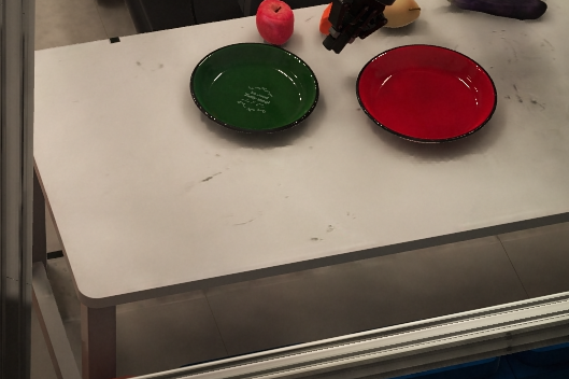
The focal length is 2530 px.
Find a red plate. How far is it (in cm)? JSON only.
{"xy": [458, 100], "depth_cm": 443.6}
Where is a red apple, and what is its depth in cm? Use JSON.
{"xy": [268, 20], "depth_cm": 447.5}
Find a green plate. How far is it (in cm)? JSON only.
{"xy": [227, 80], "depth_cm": 444.3}
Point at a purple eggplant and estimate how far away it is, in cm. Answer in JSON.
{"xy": [475, 2], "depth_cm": 459.8}
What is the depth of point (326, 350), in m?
4.063
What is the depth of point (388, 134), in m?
4.372
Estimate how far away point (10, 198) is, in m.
3.548
